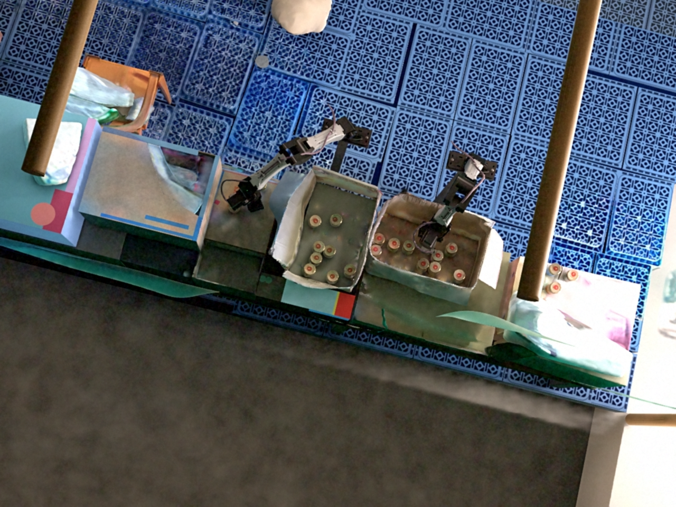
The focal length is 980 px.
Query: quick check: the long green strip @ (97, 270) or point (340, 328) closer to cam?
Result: The long green strip @ (97, 270).
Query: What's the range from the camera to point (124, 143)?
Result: About 3.97 m.
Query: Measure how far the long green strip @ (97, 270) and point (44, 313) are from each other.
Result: About 1.16 m.
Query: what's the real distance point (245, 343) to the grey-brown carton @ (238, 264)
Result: About 0.88 m.
